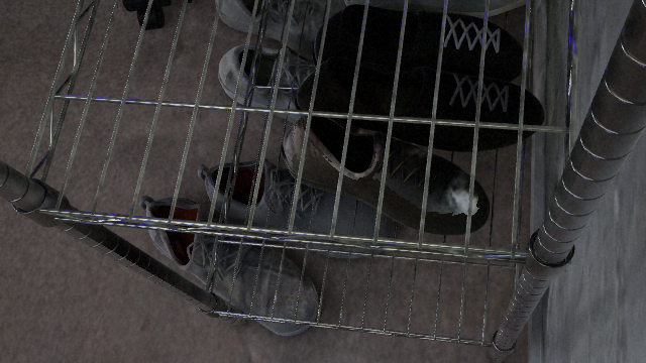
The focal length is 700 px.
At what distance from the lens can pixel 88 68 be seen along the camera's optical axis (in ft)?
4.20

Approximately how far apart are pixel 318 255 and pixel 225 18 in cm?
46.1

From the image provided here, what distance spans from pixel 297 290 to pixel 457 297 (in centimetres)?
23.6

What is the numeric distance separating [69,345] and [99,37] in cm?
56.3

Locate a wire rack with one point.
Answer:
[568,207]

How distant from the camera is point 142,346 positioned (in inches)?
42.46

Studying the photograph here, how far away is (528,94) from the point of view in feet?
2.95

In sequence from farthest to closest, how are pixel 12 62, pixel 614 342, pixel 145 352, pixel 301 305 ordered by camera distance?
pixel 12 62 > pixel 145 352 > pixel 301 305 > pixel 614 342

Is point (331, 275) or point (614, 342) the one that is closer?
point (614, 342)

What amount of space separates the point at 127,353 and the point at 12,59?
0.62m

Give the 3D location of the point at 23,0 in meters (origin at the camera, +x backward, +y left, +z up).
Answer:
(-1.362, 0.583, 0.353)

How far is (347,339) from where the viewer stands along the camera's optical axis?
1.03 m

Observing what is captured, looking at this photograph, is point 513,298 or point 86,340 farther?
point 86,340

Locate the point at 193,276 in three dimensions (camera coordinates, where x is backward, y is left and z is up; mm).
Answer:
(-1106, 205, -151)

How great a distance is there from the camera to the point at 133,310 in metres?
1.10

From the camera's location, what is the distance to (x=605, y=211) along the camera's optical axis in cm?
59.2

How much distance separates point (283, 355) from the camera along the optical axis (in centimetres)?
104.0

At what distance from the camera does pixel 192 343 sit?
3.504 ft
